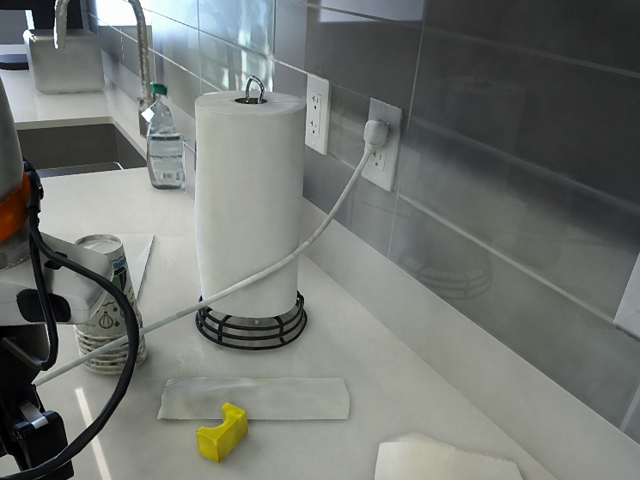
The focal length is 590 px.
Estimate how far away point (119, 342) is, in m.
0.73
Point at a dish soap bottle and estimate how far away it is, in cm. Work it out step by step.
Position in the image: (157, 158)
Edge pixels: (165, 85), (165, 189)
Apparent span = 189 - 85 = 104 px
Real span ~ 22.5 cm
Depth = focal length * real span / apparent span = 590 * 22.5 / 104 = 127.6 cm
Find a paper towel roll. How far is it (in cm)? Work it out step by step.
Position in the image: (236, 154)
Edge pixels: (195, 195), (302, 195)
Apparent span = 302 - 195 = 107 px
Real span ~ 14.1 cm
Depth = focal length * real span / apparent span = 590 * 14.1 / 107 = 77.7 cm
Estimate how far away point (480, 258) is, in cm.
70.4
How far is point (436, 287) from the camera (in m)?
0.79
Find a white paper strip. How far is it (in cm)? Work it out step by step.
Position in the image: (288, 403)
Edge pixels: (161, 397), (349, 397)
Apparent span = 349 - 161 = 188 px
Real span ~ 23.6 cm
Depth = focal length * real span / apparent span = 590 * 23.6 / 188 = 74.1 cm
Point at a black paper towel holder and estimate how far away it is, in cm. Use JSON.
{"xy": [299, 302], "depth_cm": 92.6}
